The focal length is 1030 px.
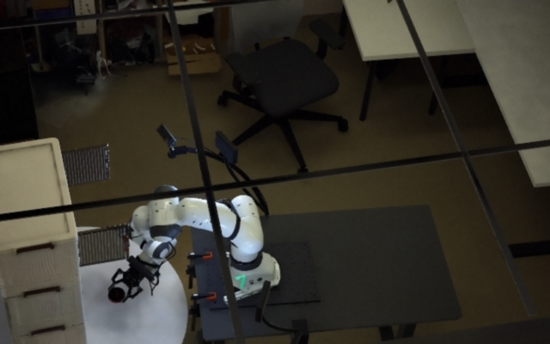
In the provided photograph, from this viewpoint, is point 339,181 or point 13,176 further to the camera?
point 339,181

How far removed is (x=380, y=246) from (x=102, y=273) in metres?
1.205

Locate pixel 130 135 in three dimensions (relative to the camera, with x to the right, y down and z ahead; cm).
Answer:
(-83.8, -21.1, 595.1)

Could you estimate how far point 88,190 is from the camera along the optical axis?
566.7cm

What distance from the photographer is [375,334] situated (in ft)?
17.059

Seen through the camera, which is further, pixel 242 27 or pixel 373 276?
pixel 242 27

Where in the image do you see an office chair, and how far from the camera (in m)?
(276,81), 5.536 m

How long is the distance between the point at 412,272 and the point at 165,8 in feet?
6.815

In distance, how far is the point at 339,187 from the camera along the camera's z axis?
19.053ft

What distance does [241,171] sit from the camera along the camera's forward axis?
4.325 metres

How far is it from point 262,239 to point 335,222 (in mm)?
660

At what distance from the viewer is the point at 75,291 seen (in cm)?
379.9

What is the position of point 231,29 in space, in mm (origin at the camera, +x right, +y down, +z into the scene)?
(-230, -753, 5444)

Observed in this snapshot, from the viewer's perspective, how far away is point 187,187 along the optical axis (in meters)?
5.733

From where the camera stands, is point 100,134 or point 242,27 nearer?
point 242,27

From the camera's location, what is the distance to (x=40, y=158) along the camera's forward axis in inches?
149.20

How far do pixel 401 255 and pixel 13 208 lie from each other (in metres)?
1.671

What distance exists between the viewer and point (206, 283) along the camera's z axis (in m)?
4.228

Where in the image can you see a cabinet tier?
[38,272]
